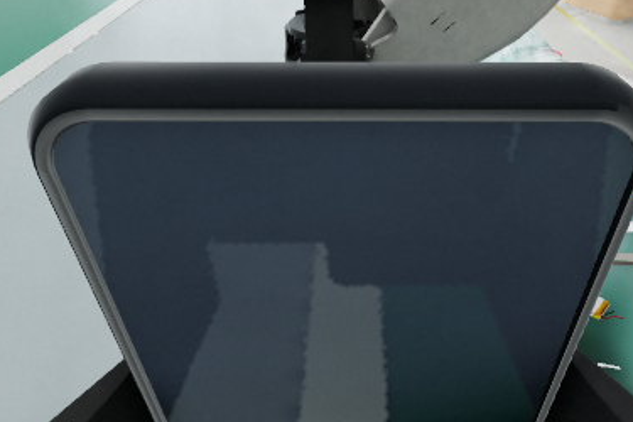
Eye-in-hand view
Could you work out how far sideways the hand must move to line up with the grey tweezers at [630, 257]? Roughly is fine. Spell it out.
eight inches right

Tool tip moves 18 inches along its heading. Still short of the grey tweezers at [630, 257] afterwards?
no

